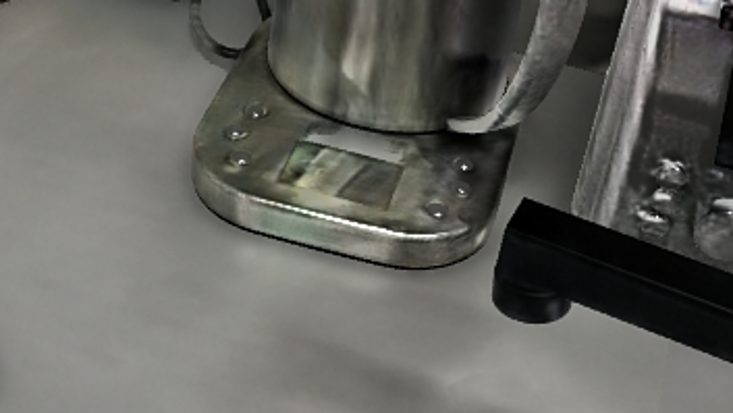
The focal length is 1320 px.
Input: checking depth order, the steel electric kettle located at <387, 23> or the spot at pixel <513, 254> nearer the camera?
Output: the spot at pixel <513, 254>
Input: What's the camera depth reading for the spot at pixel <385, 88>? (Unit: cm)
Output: 71.8 centimetres
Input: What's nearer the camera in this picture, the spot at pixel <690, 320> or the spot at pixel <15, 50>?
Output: the spot at pixel <690, 320>
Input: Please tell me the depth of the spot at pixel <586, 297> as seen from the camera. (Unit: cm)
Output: 45.1 centimetres
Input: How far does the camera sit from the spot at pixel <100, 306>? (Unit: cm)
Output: 63.6 centimetres
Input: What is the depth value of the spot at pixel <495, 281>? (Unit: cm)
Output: 46.1 centimetres
